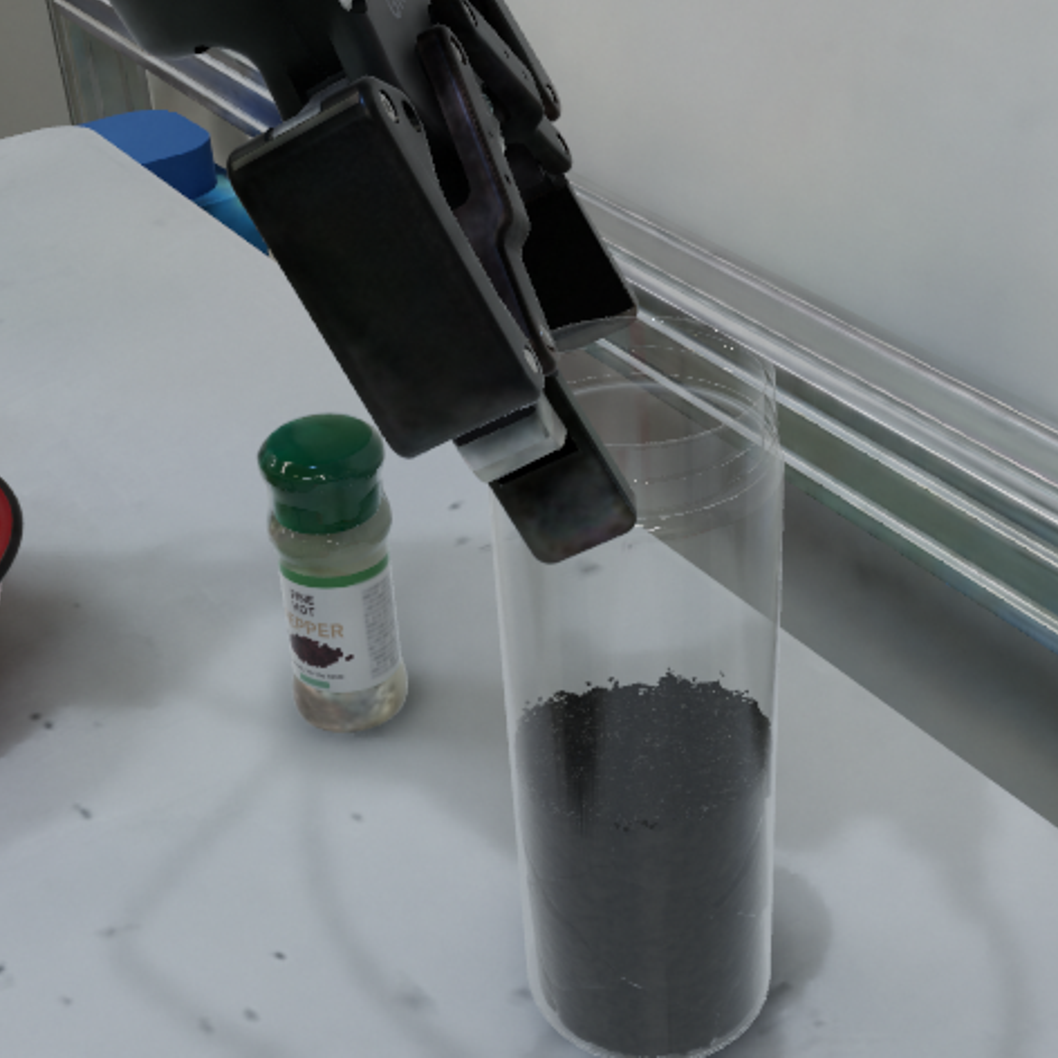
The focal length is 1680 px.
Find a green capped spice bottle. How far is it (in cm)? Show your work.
Pixel: (341, 637)
Edge pixels: (289, 647), (398, 634)
Span in the image = √((398 - 289)² + (647 - 634)²) = 110 px
Actual span ≈ 3.5 cm
Distance = focal length × actual span / span in the image = 1680 × 3.5 / 110 = 53.5 cm
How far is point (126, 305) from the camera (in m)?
0.858
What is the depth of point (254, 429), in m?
0.735
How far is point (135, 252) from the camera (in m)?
0.917
